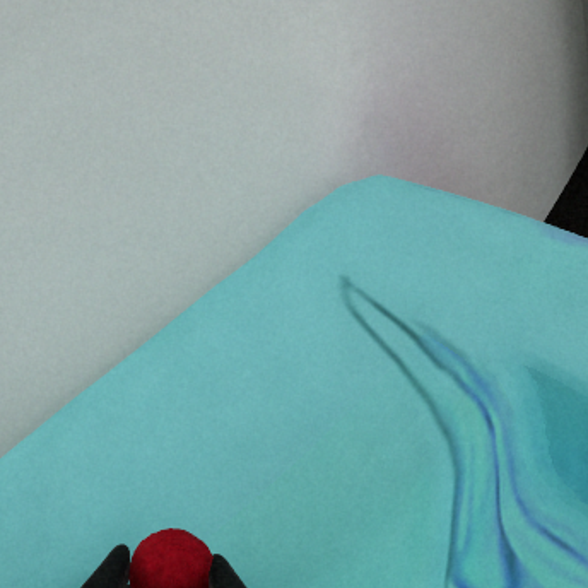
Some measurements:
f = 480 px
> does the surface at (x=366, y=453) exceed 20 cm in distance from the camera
Yep.
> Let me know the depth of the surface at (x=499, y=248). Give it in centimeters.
45.7 cm.
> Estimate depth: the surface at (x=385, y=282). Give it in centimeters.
46.9 cm.
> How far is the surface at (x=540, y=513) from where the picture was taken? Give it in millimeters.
428 mm.
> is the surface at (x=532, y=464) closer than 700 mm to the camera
Yep.
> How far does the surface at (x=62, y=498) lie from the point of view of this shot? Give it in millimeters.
358 mm.
